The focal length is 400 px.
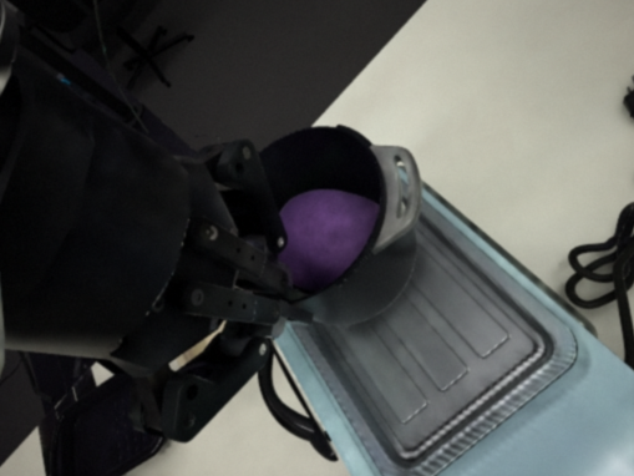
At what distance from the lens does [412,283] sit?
0.309 metres

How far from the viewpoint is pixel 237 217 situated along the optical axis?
207mm

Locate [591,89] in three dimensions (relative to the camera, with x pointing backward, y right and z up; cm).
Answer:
(-49.9, 34.2, 18.6)

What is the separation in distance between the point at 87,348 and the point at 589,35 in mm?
661

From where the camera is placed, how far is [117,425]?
0.650m

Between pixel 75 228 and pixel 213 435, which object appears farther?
pixel 213 435

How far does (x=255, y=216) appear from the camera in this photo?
20.4cm

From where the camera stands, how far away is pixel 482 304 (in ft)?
0.918

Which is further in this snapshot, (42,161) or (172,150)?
(172,150)

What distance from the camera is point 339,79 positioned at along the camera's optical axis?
184.3 cm

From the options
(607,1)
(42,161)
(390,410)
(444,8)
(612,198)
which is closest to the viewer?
(42,161)

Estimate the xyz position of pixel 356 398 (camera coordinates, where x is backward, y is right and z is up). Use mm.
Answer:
(-291, 29, -116)

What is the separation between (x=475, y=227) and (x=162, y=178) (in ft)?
0.918

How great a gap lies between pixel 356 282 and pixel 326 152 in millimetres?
102

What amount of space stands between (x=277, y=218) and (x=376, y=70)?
57.0 centimetres

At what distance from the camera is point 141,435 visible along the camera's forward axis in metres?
0.622

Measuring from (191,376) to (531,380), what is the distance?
0.201 meters

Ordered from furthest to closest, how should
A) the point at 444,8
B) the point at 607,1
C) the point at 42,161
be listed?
the point at 444,8
the point at 607,1
the point at 42,161

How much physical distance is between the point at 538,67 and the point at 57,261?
0.624 m

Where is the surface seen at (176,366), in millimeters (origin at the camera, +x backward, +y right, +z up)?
(-644, -226, -207)

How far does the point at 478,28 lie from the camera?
0.615 m

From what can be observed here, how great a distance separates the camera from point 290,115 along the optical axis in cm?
190.7

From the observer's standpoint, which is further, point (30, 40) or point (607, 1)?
point (30, 40)
